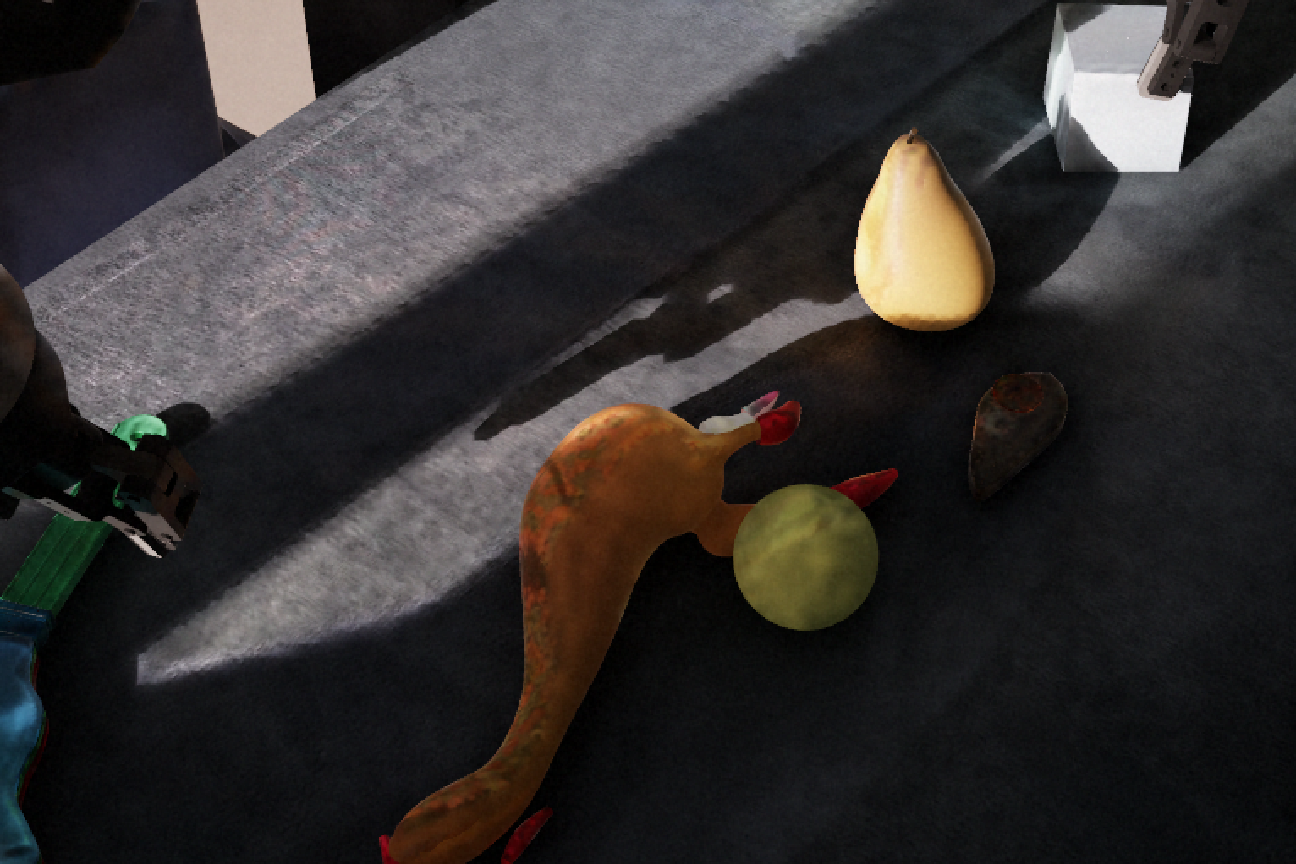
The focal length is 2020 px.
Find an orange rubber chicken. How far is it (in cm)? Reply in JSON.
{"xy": [591, 486], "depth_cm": 89.6}
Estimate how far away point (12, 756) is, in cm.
82.9
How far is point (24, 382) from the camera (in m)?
0.695
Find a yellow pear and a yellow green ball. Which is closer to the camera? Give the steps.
Yellow pear: pixel (926, 269), depth: about 103.6 cm
Yellow green ball: pixel (812, 533), depth: about 88.8 cm
Compare the depths: 88.8 < 103.6
Closer to the camera: yellow green ball
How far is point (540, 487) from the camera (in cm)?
89.9
